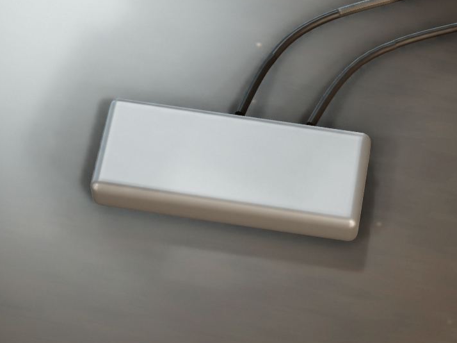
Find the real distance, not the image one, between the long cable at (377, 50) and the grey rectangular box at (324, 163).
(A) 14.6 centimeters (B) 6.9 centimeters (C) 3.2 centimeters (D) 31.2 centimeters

B

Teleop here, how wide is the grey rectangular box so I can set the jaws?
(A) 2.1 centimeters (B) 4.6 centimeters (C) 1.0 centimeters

B

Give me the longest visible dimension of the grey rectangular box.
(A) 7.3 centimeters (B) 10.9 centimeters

B

